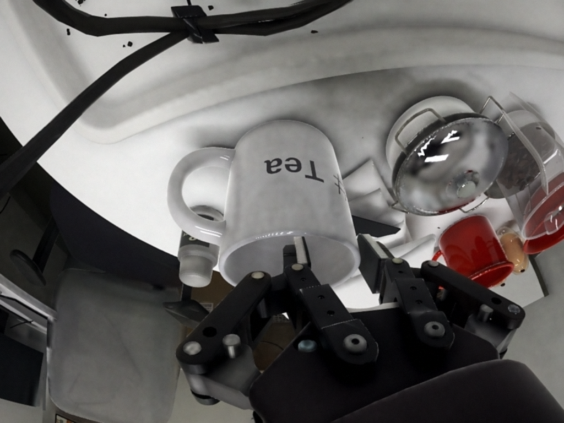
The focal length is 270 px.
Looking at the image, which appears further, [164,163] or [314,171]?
[164,163]

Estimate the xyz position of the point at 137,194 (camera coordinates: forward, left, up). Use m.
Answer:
(0.231, 0.139, 0.016)

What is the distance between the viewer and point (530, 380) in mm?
27

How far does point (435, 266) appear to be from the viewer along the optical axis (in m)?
0.11

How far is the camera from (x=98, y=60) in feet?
0.41

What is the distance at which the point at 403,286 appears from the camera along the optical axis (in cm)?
9.5

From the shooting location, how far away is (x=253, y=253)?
0.19m

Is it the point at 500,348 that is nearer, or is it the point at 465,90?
the point at 500,348

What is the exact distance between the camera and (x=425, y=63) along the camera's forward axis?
11.6 centimetres

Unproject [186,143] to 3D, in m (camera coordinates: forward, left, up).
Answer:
(0.191, 0.073, 0.052)

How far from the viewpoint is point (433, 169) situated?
14.9 centimetres

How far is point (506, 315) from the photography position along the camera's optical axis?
0.238 ft

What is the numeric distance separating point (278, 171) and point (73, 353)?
3.498 ft

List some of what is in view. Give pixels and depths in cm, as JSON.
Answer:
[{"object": "white mug", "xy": [261, 206], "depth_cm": 13.1}, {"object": "pot lid", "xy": [480, 147], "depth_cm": 13.4}]

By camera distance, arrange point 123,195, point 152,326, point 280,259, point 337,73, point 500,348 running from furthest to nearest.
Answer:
point 152,326 > point 123,195 > point 280,259 > point 337,73 > point 500,348

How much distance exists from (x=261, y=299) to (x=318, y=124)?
129 mm

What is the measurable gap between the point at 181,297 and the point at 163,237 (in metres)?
0.51

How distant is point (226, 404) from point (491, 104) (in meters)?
1.52
